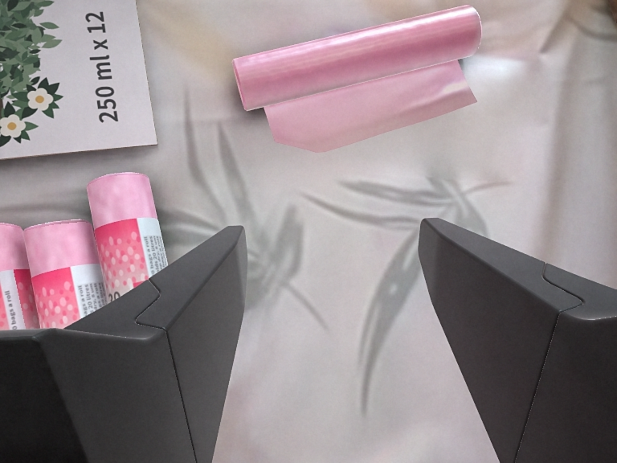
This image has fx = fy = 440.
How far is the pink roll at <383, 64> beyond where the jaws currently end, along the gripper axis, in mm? Depth-wise, along the approach, the pink roll at <383, 64> lies in front of the fingers by 128 mm.
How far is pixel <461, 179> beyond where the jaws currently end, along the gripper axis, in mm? Depth-wise, along the approach, pixel <461, 179> lies in front of the fingers by 115 mm.
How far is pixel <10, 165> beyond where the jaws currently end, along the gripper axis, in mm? Depth-wise, along the approach, pixel <10, 165> lies in front of the fingers by 108 mm.
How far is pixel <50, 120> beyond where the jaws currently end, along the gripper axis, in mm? Depth-wise, along the approach, pixel <50, 120> lies in front of the fingers by 115 mm.
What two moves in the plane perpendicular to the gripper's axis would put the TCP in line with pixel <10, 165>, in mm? In the gripper's frame, pointing the fingers straight at pixel <10, 165> calls for a shift of 146 mm to the left and 15 mm down.
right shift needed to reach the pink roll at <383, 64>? yes
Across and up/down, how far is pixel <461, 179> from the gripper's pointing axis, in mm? The sideways and vertical offset from the gripper's axis to pixel <461, 179> is 78 mm to the right and 28 mm down.
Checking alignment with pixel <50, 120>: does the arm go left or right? For alignment with pixel <50, 120>, the direction of travel is left.
